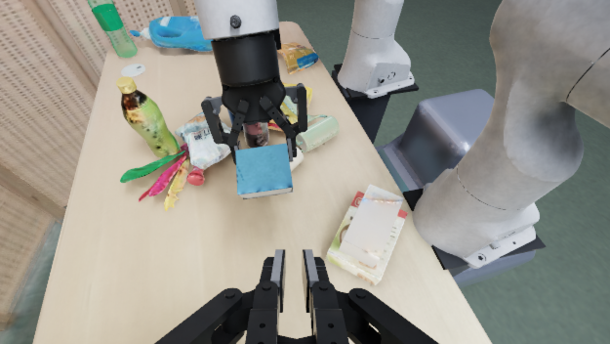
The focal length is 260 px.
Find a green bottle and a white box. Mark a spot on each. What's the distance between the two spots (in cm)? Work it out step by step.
Green bottle: at (150, 116), depth ≈ 51.8 cm
White box: at (374, 218), depth ≈ 43.1 cm
Offset in the image plane ≈ 46.4 cm
Depth offset = 51.8 - 43.1 = 8.7 cm
Distance = √(offset in the image plane² + depth offset²) = √(46.4² + 8.7²) = 47.2 cm
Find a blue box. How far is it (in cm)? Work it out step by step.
Location: (254, 171)
Opposite edges: (236, 175), (289, 167)
Apparent span = √((289 - 236)² + (175 - 167)²) = 54 px
Real span ≈ 6.8 cm
Distance from the camera = focal length × real span / apparent span = 260 × 6.8 / 54 = 32.7 cm
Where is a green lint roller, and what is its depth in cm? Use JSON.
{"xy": [314, 137], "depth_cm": 59.0}
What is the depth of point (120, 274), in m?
0.466
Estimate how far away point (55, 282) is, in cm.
45.8
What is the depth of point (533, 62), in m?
0.261
